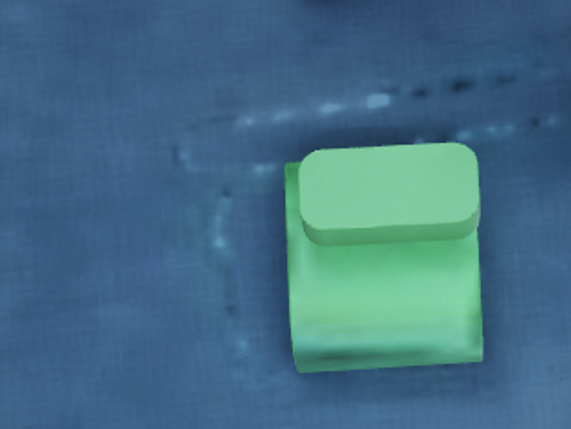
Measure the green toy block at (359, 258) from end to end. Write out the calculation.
Actual size ≈ 6.4 cm
Edge pixels: (287, 262), (478, 252)
Size in pixels = √((478 - 287)² + (262 - 252)²) = 191 px
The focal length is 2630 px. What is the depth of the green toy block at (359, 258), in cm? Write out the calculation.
Depth = focal length · actual size / size in pixels = 2630 · 6.4 / 191 = 88.1 cm
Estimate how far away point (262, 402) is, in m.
0.897
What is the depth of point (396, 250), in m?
0.880
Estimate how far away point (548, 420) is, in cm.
90.0
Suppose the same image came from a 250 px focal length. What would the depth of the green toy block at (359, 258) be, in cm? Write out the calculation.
Depth = focal length · actual size / size in pixels = 250 · 6.4 / 191 = 8.4 cm
